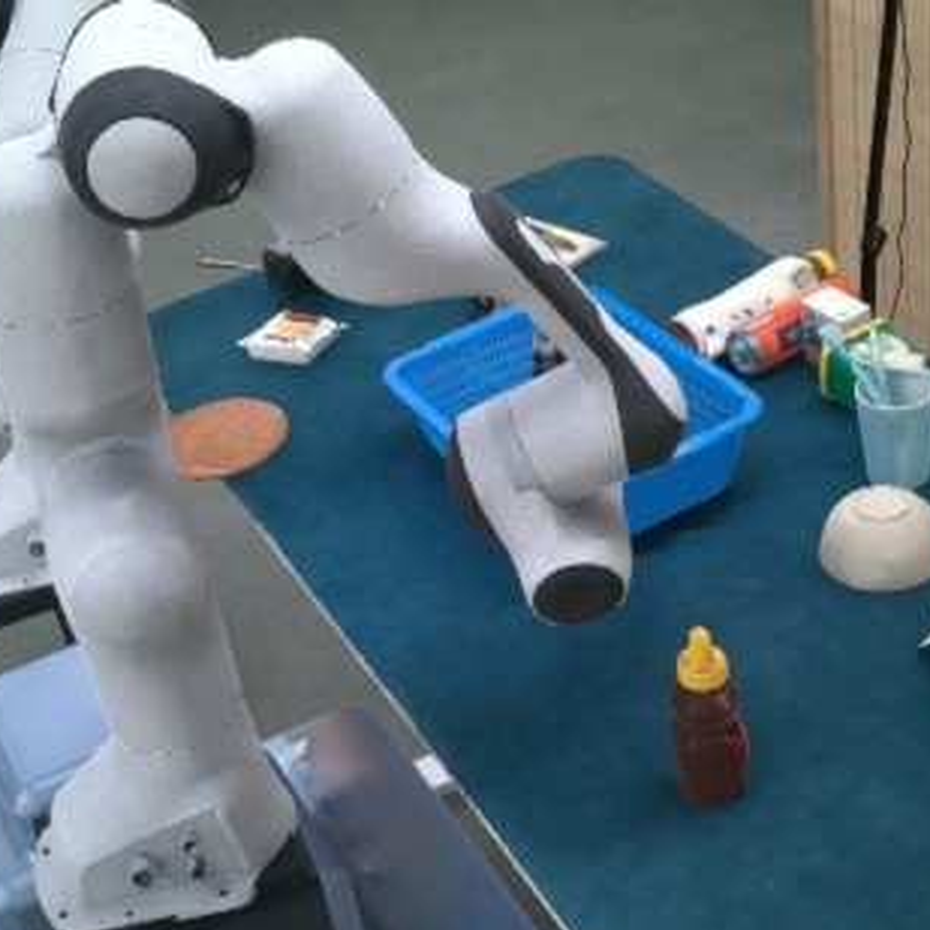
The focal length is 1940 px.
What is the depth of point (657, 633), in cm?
178.5
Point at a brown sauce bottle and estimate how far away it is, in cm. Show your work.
Location: (696, 723)
Opposite edges: (671, 744), (745, 740)
Apparent size = sqrt((745 - 671)^2 + (744 - 740)^2) = 74 px
Actual size ≈ 6.0 cm
Distance from the camera = focal length * actual size / apparent size = 1940 * 6.0 / 74 = 157.3 cm
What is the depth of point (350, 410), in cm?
219.2
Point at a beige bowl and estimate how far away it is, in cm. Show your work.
Location: (892, 522)
Opposite edges: (883, 485), (883, 592)
Apparent size = 592 - 485 = 107 px
Actual size ≈ 10.3 cm
Distance from the camera = focal length * actual size / apparent size = 1940 * 10.3 / 107 = 186.7 cm
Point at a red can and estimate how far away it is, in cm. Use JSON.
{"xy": [771, 341], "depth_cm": 208.2}
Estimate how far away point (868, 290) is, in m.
2.49
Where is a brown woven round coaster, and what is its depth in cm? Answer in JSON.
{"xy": [227, 425], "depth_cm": 220.2}
